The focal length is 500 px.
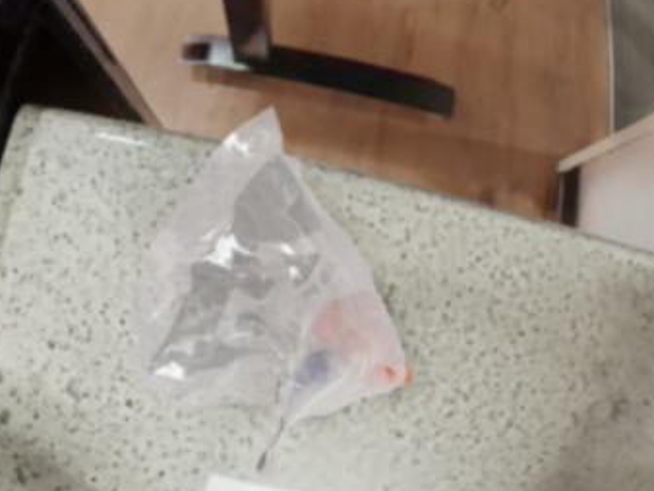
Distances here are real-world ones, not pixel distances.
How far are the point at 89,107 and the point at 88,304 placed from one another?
0.692 ft

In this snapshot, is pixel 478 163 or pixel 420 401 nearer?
pixel 420 401

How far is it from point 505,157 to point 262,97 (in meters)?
0.638

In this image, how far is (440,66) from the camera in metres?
1.237

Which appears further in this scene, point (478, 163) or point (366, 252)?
point (478, 163)

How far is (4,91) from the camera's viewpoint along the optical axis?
25.7cm

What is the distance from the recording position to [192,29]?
1176 mm

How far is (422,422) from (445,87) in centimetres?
98.1

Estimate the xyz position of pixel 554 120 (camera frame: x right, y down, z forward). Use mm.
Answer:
(631, -333, 1262)

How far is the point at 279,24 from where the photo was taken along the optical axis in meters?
1.201

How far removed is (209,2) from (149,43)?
0.193 m

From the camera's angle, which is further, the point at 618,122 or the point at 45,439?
the point at 618,122

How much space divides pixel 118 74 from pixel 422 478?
43.4 centimetres

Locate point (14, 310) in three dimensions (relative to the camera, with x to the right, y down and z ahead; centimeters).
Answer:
(-19.1, 4.2, 26.6)

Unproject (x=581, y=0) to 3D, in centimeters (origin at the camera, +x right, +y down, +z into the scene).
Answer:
(82.0, -75.0, 131.8)

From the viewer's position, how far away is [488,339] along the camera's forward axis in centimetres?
29.6

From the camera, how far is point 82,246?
10.79 inches

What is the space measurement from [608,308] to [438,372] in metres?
0.131

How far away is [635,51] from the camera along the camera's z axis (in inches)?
51.96

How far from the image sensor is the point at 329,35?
121.2 cm

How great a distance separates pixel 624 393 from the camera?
0.996 ft
